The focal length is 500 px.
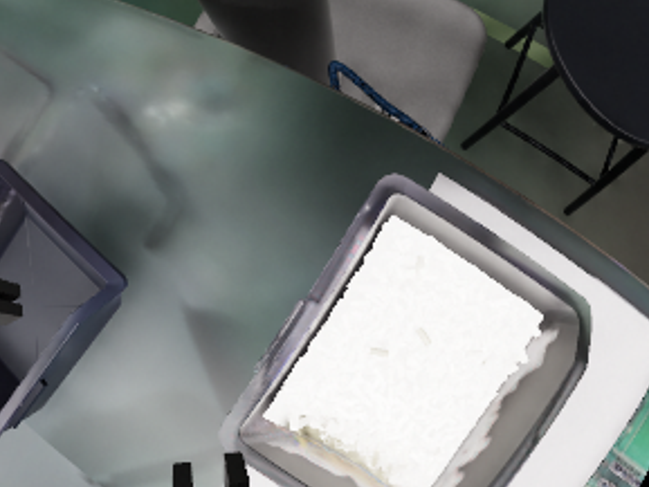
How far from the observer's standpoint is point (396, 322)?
0.863 feet

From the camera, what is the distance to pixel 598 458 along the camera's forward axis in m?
0.28

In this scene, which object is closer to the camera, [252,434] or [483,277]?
[252,434]

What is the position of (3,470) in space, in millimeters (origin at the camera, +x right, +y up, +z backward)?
(-248, -190, -311)

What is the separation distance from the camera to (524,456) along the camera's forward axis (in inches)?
8.29

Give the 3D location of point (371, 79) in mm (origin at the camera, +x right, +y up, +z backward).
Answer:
(86, 262, -781)

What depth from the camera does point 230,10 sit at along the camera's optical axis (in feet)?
1.28

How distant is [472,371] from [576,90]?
48.4cm

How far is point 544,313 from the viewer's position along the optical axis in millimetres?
267

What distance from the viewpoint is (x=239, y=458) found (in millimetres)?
179

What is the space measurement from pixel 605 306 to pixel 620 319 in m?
0.02

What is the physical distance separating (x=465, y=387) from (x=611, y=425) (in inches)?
4.96

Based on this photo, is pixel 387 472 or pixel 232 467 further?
pixel 387 472

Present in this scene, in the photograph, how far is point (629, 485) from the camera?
0.27m

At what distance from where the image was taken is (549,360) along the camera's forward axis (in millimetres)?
237

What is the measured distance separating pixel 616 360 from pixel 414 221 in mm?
168
